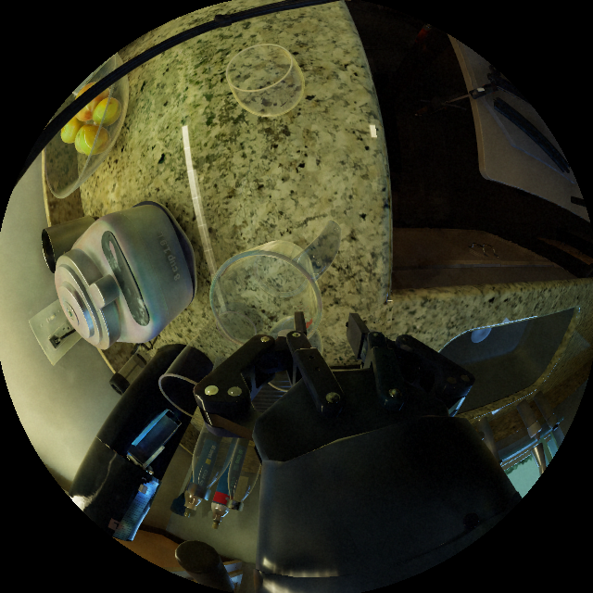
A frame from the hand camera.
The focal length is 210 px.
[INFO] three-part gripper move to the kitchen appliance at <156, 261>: 20.1 cm to the left, 4.6 cm up and 7.4 cm forward
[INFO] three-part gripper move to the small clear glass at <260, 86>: 7.0 cm to the left, 28.5 cm up and 10.2 cm forward
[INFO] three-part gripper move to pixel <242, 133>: 9.5 cm to the left, 21.5 cm up and 12.3 cm forward
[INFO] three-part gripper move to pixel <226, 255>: 12.8 cm to the left, 3.8 cm up and 15.6 cm forward
